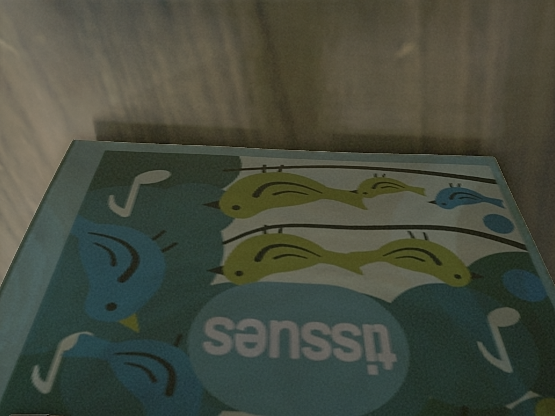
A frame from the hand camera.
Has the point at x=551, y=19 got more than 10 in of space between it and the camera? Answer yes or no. no
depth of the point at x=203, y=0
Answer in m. Maybe 0.145 m.
